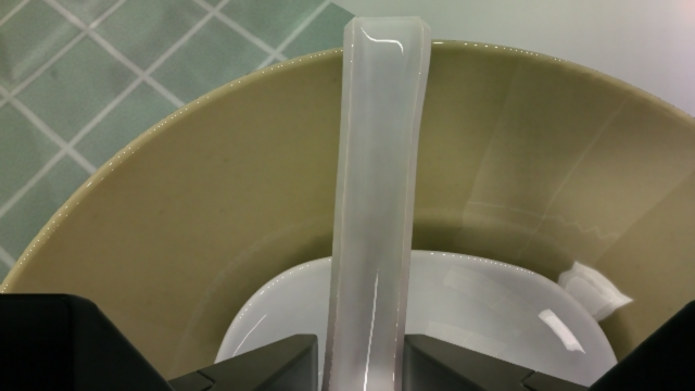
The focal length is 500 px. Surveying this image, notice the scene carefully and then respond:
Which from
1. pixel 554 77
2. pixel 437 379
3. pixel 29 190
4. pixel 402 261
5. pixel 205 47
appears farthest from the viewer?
pixel 205 47

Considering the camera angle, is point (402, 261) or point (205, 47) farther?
point (205, 47)

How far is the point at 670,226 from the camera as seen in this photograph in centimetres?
14.4

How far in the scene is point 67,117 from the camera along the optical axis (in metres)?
0.226

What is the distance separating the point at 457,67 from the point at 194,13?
158mm

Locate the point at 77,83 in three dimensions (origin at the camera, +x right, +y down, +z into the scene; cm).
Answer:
(-12.5, -5.2, 23.2)

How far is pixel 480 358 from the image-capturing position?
2.69 inches

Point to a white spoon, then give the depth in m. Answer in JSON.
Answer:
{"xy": [373, 149], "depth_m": 0.089}

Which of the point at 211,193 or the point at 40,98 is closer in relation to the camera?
the point at 211,193

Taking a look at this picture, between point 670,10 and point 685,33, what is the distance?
0.047 ft

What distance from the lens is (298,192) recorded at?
0.525 ft

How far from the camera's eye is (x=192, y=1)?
0.249 meters

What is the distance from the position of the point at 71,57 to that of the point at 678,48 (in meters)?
0.289

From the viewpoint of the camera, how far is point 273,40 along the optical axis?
0.791 feet

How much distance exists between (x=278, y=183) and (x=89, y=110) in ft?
0.407

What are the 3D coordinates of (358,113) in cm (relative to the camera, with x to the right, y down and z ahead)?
(0.2, -1.4, 8.7)

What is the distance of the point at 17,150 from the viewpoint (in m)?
0.220

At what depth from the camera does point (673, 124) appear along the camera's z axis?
0.435 feet
